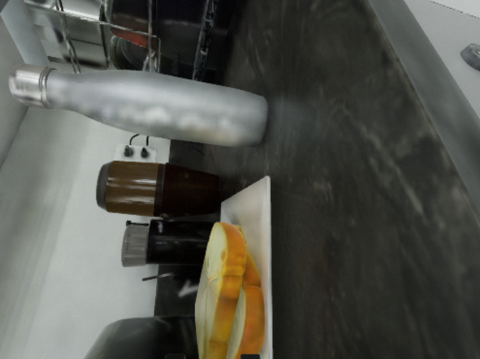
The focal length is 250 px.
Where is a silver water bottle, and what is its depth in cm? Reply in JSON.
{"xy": [193, 103], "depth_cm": 25.9}
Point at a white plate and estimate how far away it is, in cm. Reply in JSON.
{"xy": [254, 208], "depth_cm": 27.1}
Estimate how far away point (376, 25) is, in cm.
14.3
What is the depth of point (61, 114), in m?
0.729
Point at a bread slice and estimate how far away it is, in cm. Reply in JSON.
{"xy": [214, 273], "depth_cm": 25.8}
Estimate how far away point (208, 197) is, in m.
0.479
